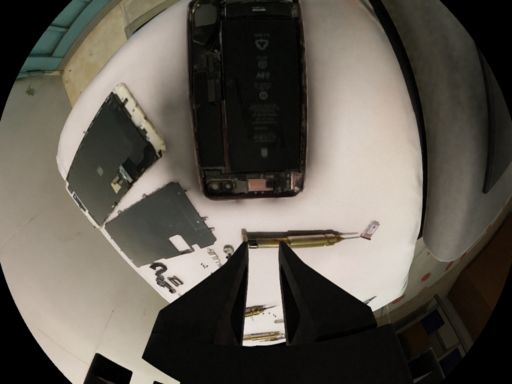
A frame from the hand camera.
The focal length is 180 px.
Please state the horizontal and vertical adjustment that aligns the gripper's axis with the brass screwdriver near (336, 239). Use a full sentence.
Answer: It's 6.8 centimeters right and 2.2 centimeters down in the gripper's frame.
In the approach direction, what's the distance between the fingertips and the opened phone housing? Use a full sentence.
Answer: For the fingertips to be even with the opened phone housing, the arm must advance 3.4 centimeters.
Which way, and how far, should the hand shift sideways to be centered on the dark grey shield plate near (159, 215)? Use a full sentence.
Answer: Centering the tool tip on the dark grey shield plate calls for a sideways translation of 9.4 centimeters left.
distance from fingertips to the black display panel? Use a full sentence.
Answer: From the end effector fingertips to the black display panel it is 14.1 centimeters.
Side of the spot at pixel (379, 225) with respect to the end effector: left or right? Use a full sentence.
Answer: To reach the spot at pixel (379, 225), the hand has to go right.
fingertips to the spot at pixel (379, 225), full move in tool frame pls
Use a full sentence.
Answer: It's 12.0 centimeters right, 1.4 centimeters down and 4.0 centimeters forward in the gripper's frame.
